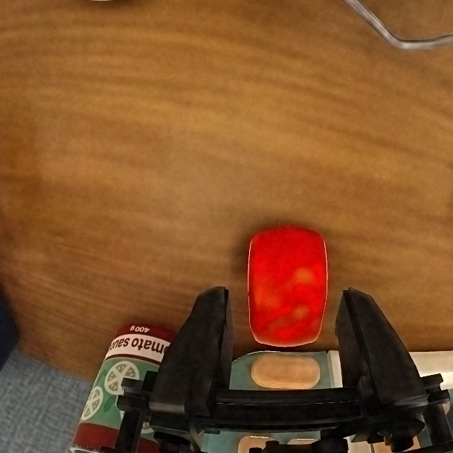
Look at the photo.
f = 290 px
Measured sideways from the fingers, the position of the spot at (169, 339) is 6cm left.
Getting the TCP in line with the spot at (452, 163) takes 7cm right and 5cm up.
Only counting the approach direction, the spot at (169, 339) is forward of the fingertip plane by 2cm.
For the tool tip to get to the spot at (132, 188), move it 6cm left, 4cm up and 2cm forward.
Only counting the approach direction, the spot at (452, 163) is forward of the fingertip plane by 2cm.
